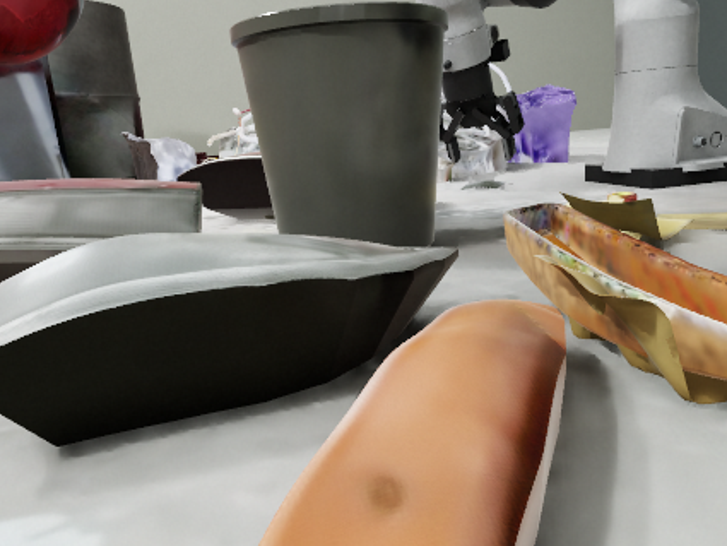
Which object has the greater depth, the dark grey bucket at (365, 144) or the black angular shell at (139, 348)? The dark grey bucket.
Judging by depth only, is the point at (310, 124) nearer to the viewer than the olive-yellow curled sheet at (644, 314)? No.
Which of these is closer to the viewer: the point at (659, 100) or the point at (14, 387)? The point at (14, 387).
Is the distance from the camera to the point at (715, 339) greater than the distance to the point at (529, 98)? No.
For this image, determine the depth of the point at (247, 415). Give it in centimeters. 27.1 centimetres.
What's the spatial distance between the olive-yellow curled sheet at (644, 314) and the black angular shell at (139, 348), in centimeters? 20.2 centimetres.
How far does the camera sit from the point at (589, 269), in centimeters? 29.5 centimetres.
